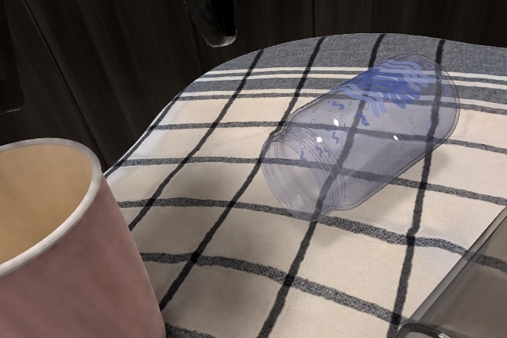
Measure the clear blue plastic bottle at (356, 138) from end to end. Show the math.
Actual size ≈ 13.0 cm
Edges: (273, 193), (450, 76)
Size in pixels = √((450 − 273)² + (193 − 76)²) = 212 px
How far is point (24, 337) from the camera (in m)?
0.127
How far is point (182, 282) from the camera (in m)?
0.229
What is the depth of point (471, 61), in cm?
37.2
